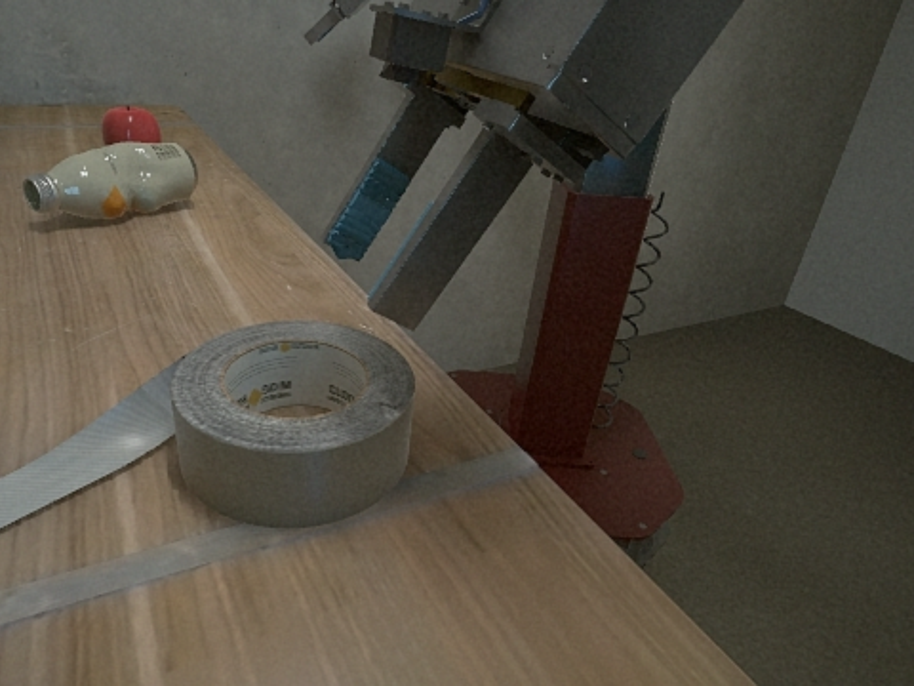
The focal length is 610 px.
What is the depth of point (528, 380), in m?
1.147
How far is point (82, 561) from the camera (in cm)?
27.7
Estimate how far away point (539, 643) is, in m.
0.256
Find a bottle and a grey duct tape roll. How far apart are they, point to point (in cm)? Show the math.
Bottle: at (138, 174), depth ≈ 66.7 cm
Grey duct tape roll: at (238, 439), depth ≈ 28.3 cm
Gap across the image ≈ 30.9 cm
Depth gap = 66.7 - 28.3 = 38.4 cm
Distance = sqrt(gap across the image^2 + depth gap^2) = sqrt(30.9^2 + 38.4^2) = 49.3 cm
